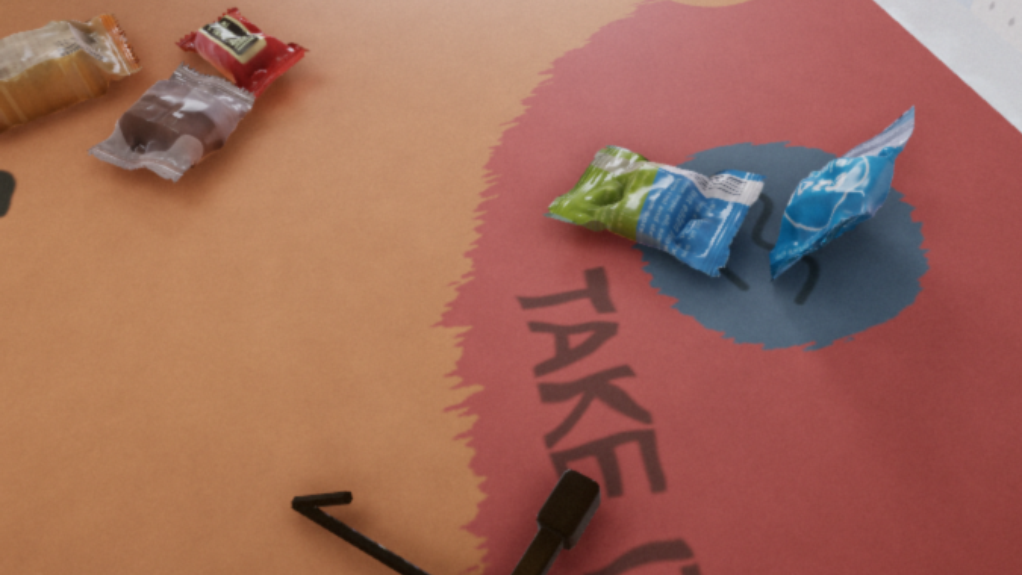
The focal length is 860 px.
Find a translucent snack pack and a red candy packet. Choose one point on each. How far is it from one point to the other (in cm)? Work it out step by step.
Translucent snack pack: at (174, 136), depth: about 30.0 cm
Red candy packet: at (220, 43), depth: about 34.0 cm
Gap in the image plane: about 4.3 cm
Depth gap = 34.0 - 30.0 = 4.0 cm
Distance = sqrt(gap in the image plane^2 + depth gap^2) = sqrt(4.3^2 + 4.0^2) = 5.9 cm
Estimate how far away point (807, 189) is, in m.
0.259
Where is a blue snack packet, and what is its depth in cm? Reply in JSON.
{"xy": [866, 185], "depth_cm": 24.7}
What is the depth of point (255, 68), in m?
0.339
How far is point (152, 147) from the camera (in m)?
0.304
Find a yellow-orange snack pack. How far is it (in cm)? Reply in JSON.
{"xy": [71, 64], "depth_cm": 33.1}
